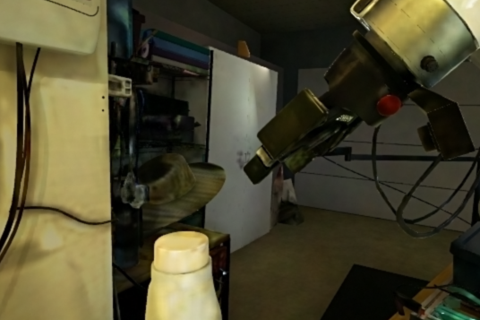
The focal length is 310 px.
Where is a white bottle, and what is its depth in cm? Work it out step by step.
Pixel: (173, 307)
Edges: (145, 311), (220, 311)
Span in pixels = 220 - 145 = 75 px
True span: about 8.3 cm
Depth = focal length * true span / span in pixels = 310 * 8.3 / 75 = 34.3 cm
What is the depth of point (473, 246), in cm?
107.9
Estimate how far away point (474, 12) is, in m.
0.22
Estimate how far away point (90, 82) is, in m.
0.47
